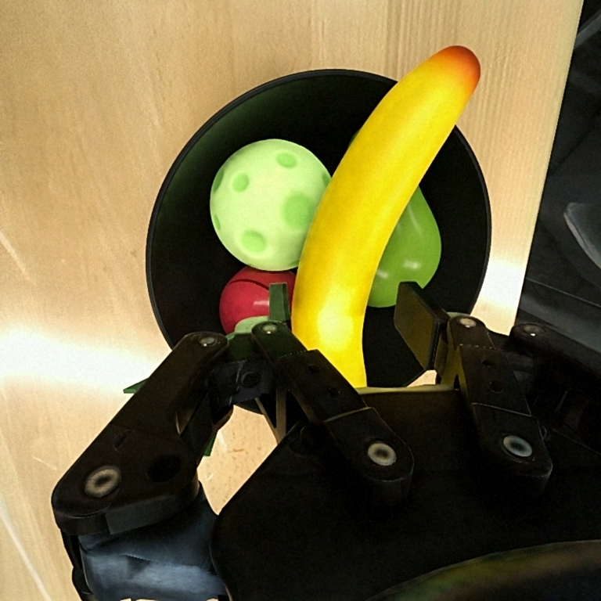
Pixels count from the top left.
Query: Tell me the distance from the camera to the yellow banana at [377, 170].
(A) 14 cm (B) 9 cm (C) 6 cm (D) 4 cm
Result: A
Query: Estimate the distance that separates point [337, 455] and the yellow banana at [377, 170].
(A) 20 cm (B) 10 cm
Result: B
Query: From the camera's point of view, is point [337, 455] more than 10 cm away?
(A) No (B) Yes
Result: A
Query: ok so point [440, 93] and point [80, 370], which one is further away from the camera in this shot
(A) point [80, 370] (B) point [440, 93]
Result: A
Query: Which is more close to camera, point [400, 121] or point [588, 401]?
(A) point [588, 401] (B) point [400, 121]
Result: A
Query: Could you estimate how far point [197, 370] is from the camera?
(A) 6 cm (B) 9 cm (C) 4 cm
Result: B
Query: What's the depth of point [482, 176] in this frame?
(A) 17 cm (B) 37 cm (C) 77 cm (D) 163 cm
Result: A
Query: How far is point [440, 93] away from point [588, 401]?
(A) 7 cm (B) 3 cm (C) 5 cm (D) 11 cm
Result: D
